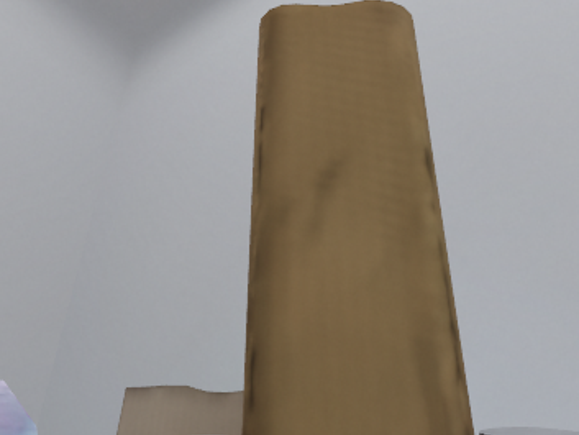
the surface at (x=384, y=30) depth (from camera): 7 inches.
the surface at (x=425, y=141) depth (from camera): 6 inches.
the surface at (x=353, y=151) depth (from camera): 6 inches.
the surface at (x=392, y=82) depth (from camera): 7 inches.
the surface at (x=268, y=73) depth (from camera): 7 inches.
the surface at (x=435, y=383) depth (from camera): 5 inches.
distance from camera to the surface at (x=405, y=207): 6 inches.
